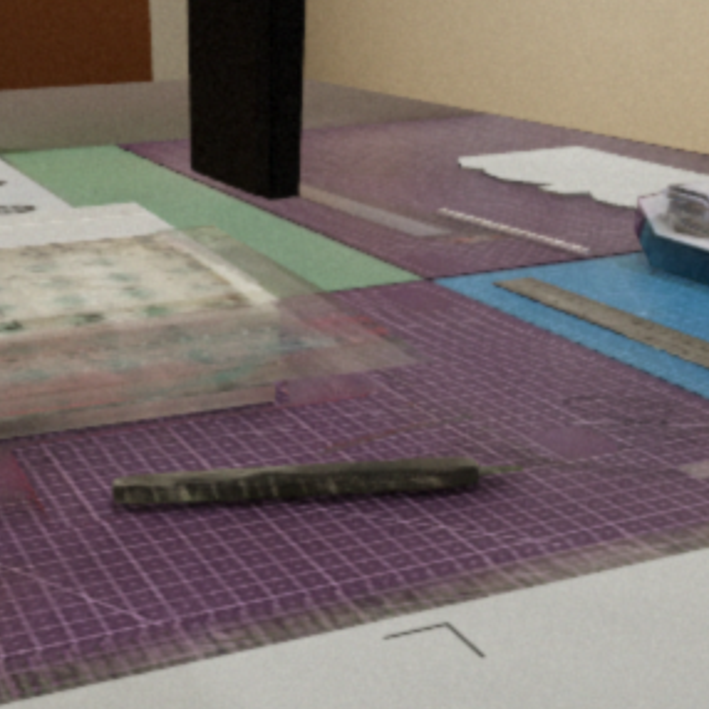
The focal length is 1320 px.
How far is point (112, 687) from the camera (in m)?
0.338
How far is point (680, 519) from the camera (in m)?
0.432
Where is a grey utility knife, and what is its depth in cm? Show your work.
Location: (281, 477)
Edges: (111, 490), (522, 468)
Size in pixels = √((522 − 111)² + (490 − 468)²) = 412 px
Actual size ≈ 14.3 cm
Distance from the camera = focal length × actual size ÷ size in pixels = 1320 × 14.3 ÷ 412 = 45.8 cm
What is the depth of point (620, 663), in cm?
34.4
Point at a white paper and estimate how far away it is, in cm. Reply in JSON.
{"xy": [137, 216], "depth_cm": 71.9}
